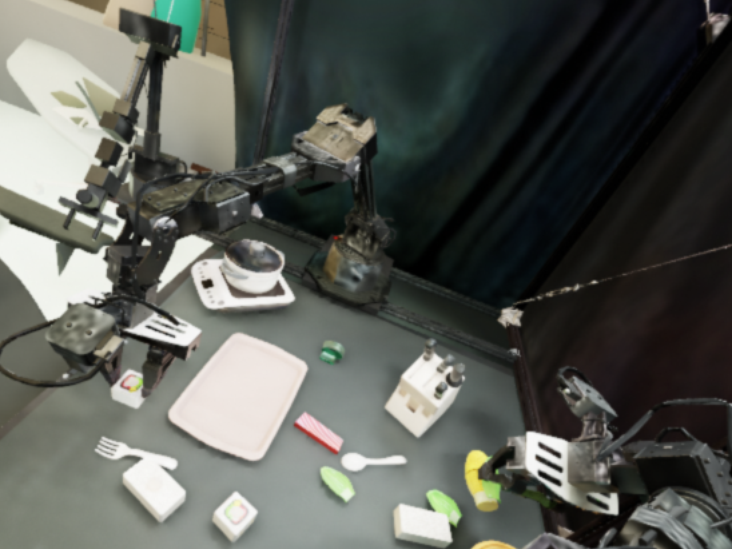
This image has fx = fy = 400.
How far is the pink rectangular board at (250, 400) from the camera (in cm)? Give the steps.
Physical size ≈ 15.3 cm
Edges: (200, 372), (284, 419)
Size in the image = √((284 − 200)² + (419 − 372)²) = 96 px
Depth = focal length × physical size ÷ size in the image = 400 × 15.3 ÷ 96 = 63.8 cm
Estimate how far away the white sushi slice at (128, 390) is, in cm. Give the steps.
Physical size ≈ 4.1 cm
Edges: (124, 403), (136, 372)
Size in the image = √((136 − 124)² + (403 − 372)²) = 33 px
Depth = focal length × physical size ÷ size in the image = 400 × 4.1 ÷ 33 = 49.7 cm
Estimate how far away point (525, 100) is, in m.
0.793
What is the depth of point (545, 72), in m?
0.757
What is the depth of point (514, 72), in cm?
77.8
